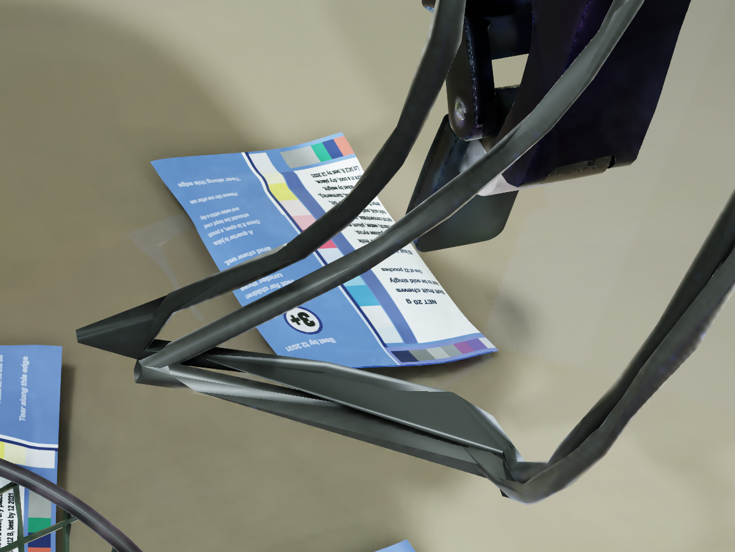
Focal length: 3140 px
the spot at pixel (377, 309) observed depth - 80.2 centimetres.
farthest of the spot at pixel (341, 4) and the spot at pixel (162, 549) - The spot at pixel (341, 4).
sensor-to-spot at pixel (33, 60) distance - 84.4 centimetres.
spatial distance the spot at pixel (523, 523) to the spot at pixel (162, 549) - 9.5 centimetres.
